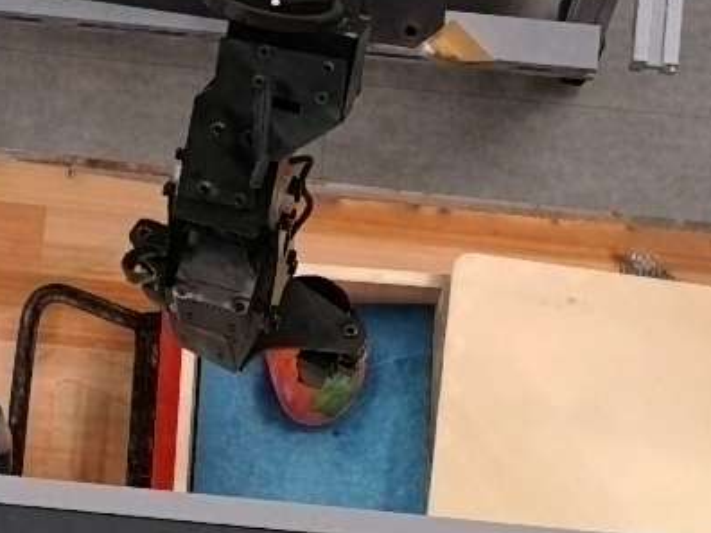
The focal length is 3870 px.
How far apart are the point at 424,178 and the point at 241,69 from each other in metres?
0.903

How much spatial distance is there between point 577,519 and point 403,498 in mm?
80

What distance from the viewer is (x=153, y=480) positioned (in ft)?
5.242

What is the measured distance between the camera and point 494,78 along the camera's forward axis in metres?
2.274

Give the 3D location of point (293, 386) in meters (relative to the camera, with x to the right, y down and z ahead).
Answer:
(-0.026, 0.050, 1.623)

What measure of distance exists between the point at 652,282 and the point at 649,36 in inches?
5.47

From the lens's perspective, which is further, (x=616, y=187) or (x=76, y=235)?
(x=616, y=187)

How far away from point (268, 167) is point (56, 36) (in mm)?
913

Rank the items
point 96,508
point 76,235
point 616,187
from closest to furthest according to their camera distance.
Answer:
1. point 96,508
2. point 76,235
3. point 616,187

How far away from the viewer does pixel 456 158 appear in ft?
7.427

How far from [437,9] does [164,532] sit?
522 millimetres

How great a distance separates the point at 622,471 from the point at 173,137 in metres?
0.722

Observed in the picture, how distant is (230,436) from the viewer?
164.0 cm

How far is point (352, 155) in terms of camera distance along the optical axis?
226.2 cm

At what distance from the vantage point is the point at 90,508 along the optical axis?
119.2cm

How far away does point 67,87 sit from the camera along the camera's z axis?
226.5 cm

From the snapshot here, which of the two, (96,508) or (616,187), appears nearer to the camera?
(96,508)

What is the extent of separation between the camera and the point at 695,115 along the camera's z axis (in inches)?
89.51

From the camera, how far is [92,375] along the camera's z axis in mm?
1693

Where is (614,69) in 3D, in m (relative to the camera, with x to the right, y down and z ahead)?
(0.153, -0.116, 2.277)

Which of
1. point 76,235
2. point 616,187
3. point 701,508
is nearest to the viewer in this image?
point 701,508

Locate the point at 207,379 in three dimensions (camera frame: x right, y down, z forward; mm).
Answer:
(-63, 48, 1647)
